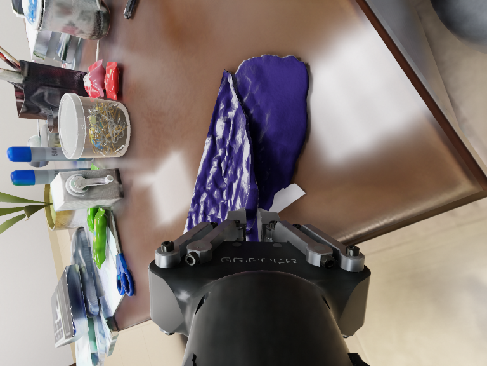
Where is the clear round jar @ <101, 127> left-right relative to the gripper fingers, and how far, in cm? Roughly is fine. 21 cm left or so.
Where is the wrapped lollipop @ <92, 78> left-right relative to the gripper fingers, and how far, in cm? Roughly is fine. 26 cm left or so.
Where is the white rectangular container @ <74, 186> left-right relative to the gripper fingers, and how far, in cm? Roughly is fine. 26 cm left or so.
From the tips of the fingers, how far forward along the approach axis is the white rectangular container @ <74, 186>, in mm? Roughly 194 mm ahead of the tips.
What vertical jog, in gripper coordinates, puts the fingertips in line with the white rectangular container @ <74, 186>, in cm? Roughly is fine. The gripper should go 3 cm down.
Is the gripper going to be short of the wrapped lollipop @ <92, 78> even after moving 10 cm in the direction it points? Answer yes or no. Yes
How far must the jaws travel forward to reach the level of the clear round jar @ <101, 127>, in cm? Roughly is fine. Looks like 20 cm.
